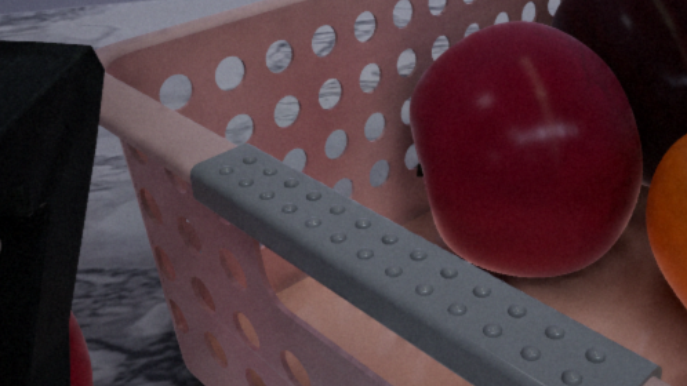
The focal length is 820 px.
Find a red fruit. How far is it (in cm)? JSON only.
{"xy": [498, 142], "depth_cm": 20.6}
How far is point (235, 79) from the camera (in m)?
0.380
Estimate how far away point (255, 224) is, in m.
0.120
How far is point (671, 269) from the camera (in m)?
0.190
